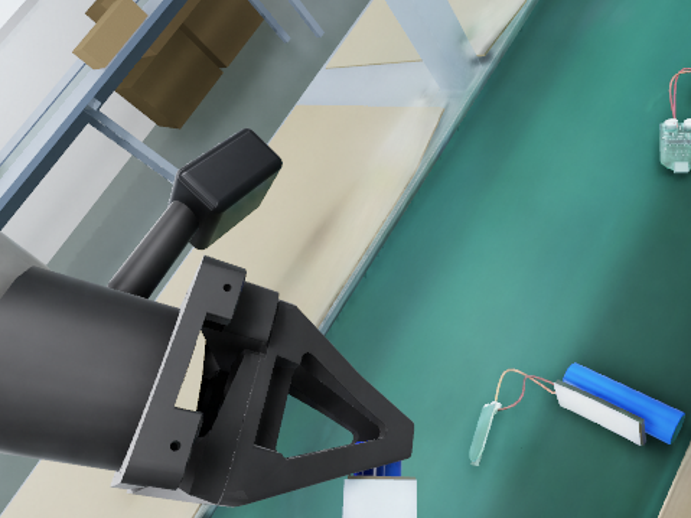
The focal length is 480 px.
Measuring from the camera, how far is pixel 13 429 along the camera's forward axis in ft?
0.460

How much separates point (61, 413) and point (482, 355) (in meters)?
0.291

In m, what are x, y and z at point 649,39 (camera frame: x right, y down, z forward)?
(0.282, -0.202, 0.419)

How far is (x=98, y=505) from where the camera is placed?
55.1cm

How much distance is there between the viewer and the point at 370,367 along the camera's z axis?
1.401 ft

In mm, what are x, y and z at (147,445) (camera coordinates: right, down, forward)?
(-48, 46, 121)

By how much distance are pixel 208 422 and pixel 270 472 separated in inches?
1.92

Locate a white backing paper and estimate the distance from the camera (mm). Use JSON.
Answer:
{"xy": [623, 426], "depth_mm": 261}

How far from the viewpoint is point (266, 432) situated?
0.158 m

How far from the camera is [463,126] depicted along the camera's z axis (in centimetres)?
52.0

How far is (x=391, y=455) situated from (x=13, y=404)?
0.402 feet

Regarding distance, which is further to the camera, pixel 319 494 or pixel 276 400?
pixel 319 494

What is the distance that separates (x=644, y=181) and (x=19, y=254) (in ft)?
1.277

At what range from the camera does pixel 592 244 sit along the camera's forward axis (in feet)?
1.151

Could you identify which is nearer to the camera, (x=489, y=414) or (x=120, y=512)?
(x=489, y=414)

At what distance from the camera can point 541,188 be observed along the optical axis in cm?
40.9

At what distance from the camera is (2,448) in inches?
5.70

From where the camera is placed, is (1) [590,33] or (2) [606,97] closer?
(2) [606,97]
